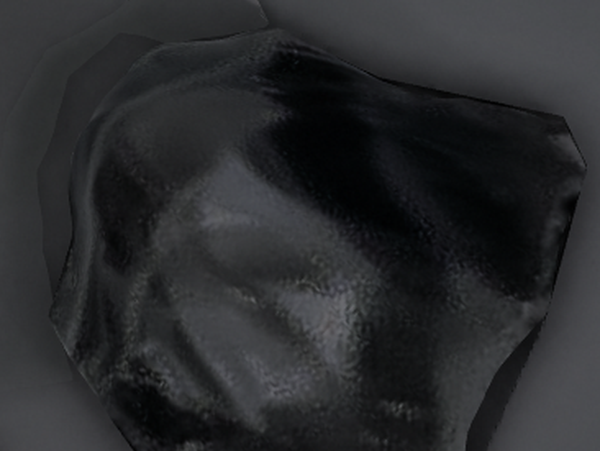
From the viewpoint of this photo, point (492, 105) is 0.674 metres away.
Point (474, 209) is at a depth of 0.656 metres.
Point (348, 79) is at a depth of 0.670 metres.
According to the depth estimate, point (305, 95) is 0.660 metres from the camera.
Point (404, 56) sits 0.685 metres from the camera.
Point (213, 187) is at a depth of 0.635 metres.
